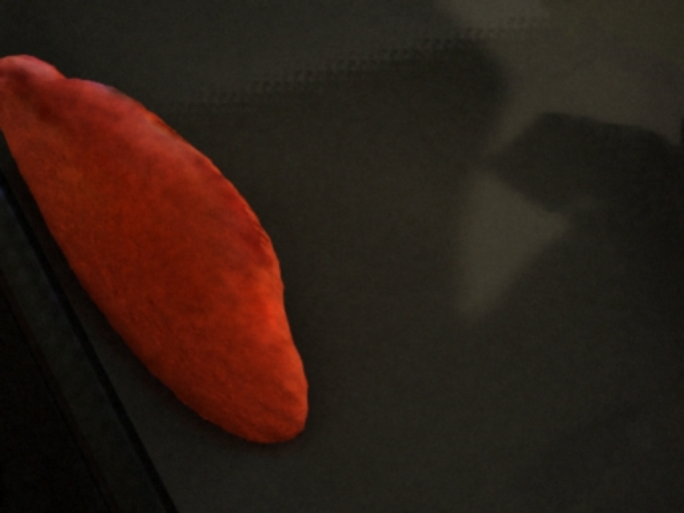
Operator: What is the distance between the camera and the spot at (501, 303)? (in inches) Leave out the unit.
Robot: 20.8
Operator: Distance of the spot at (126, 214) from the lens? (in inches) Leave out the unit.
Robot: 19.8
Operator: How far away from the viewer does the spot at (318, 131) sit? (in inches) Leave out the unit.
Robot: 22.3
Operator: Work out how far the spot at (438, 311) is from the camera's viewpoint. (in inches) Leave out the unit.
Robot: 20.6
Operator: Which of these two is further from the camera: the spot at (86, 173), the spot at (179, 48)?
Robot: spot at (179, 48)
Operator: Less than 40in between the lens and the spot at (535, 191)?
Robot: yes
Operator: How far do you reckon the spot at (438, 311) is from the spot at (179, 48)? (in inches) Leave out the unit.
Robot: 4.8
